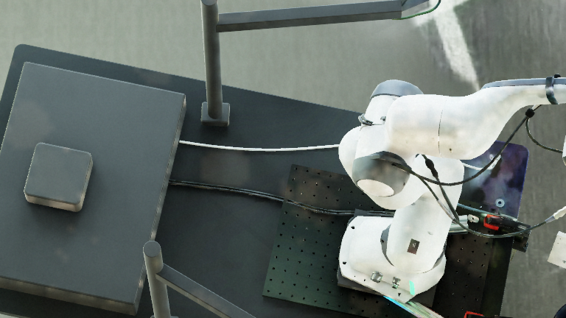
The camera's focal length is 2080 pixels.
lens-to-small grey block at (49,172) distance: 4.33 m
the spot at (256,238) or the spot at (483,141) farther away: the spot at (256,238)
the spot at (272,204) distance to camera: 4.46 m
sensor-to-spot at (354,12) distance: 4.05 m
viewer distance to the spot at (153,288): 4.03 m
